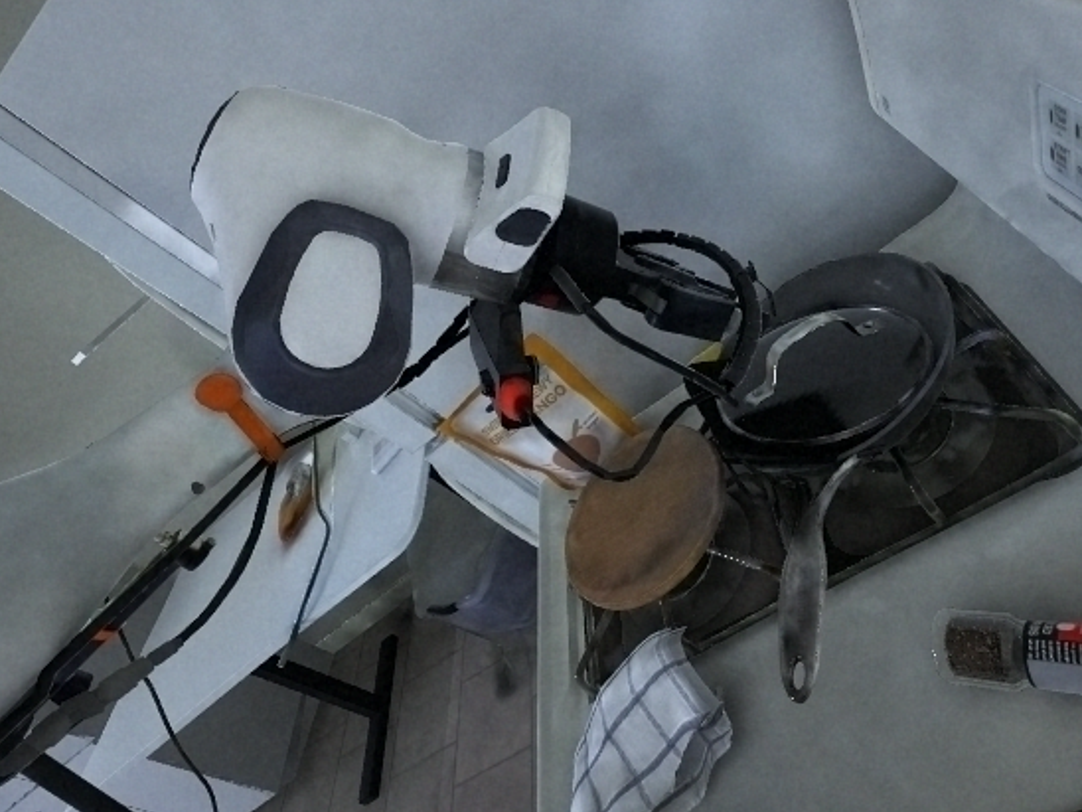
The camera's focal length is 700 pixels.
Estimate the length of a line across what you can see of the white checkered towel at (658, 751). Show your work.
Real size ≈ 10.4 cm
Edges: (588, 715), (708, 777)
Apparent size = sqrt((708 - 588)^2 + (777 - 715)^2) = 135 px
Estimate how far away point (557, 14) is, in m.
0.562
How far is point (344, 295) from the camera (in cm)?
35.3
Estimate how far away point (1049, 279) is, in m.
0.533
